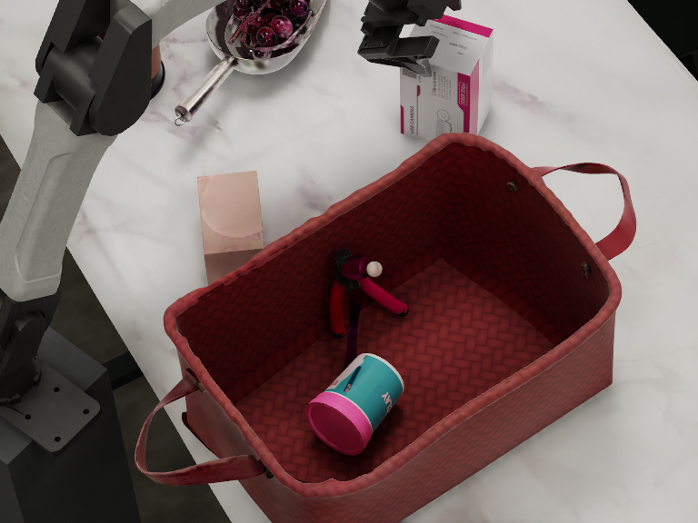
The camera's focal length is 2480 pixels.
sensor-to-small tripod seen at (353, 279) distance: 2.35 m
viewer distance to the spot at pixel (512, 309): 2.44 m
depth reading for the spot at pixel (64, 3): 2.18 m
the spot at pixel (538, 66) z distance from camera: 2.63 m
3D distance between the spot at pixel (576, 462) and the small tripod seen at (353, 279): 0.27 m
